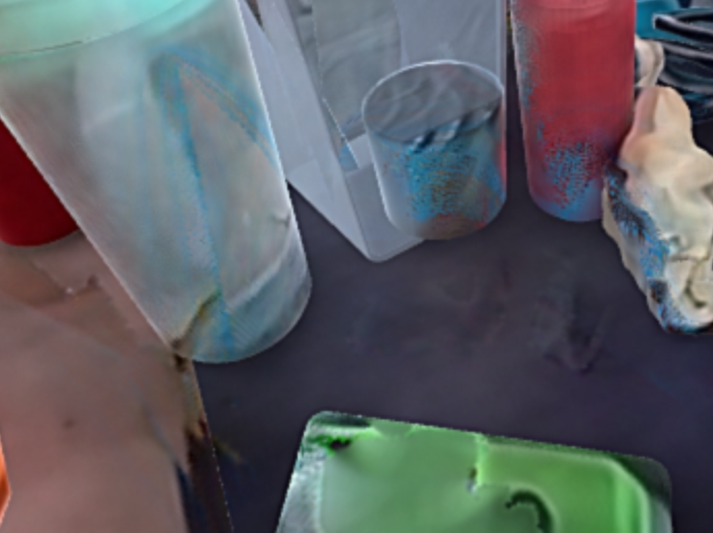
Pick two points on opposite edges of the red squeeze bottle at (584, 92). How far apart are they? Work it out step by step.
Real size ~ 6.3 cm
Endpoints: (518, 92), (633, 92)
Apparent size = 633 - 518 = 115 px
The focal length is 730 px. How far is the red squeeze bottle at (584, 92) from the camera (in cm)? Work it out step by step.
Depth = focal length * real size / apparent size = 730 * 6.3 / 115 = 40.0 cm
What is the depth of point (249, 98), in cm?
33.4
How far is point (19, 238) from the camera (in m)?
0.567
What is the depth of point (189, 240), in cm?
34.1
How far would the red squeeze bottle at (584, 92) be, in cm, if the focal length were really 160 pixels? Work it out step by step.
Depth = focal length * real size / apparent size = 160 * 6.3 / 115 = 8.8 cm
